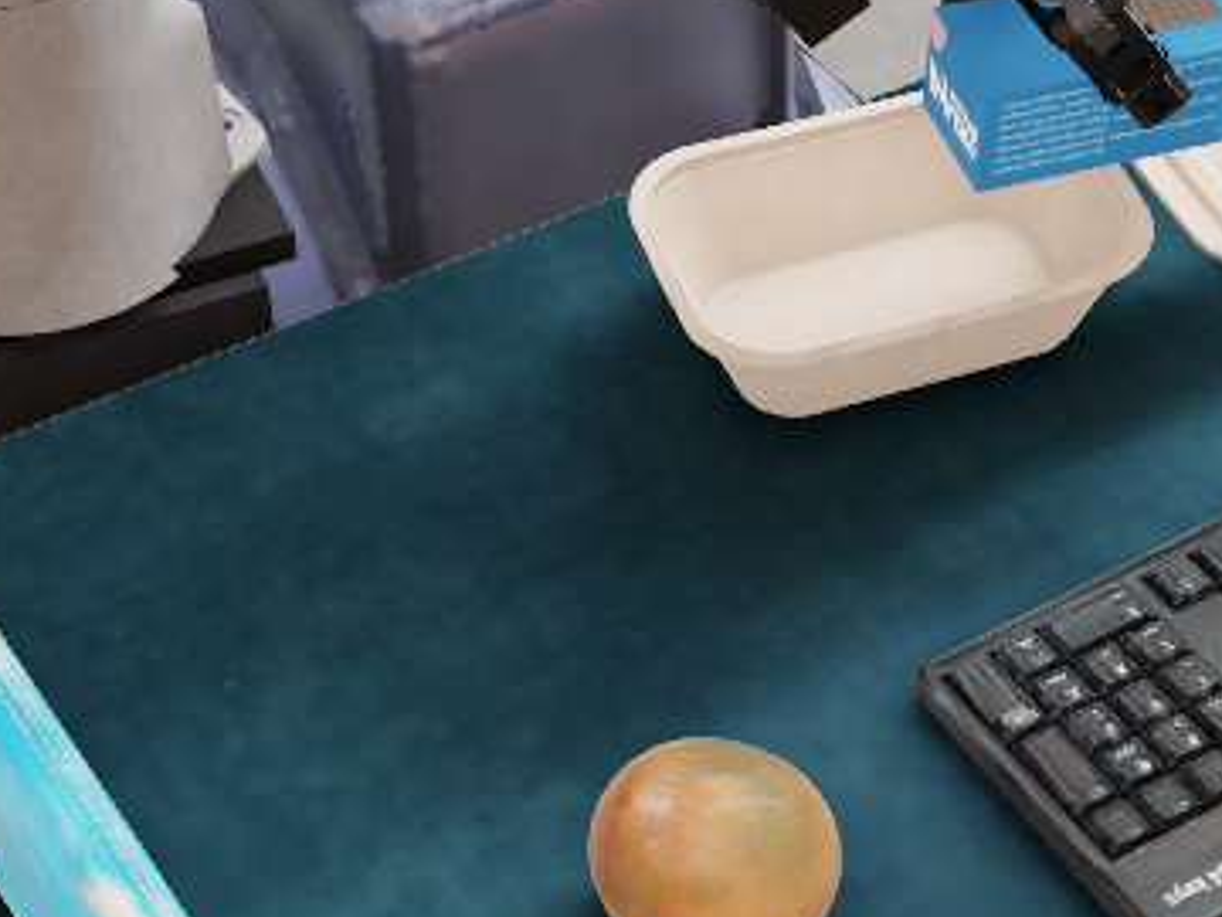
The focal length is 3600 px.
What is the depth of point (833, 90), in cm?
200.1
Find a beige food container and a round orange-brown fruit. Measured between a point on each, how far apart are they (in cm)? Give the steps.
Beige food container: at (850, 303), depth ≈ 136.8 cm
Round orange-brown fruit: at (721, 857), depth ≈ 109.6 cm
Difference across the image ≈ 17.0 cm
Depth difference = 136.8 − 109.6 = 27.2 cm
Straight-line distance = √(difference across the image² + depth difference²) = √(17.0² + 27.2²) = 32.1 cm
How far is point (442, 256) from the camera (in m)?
1.549
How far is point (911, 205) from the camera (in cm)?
139.1
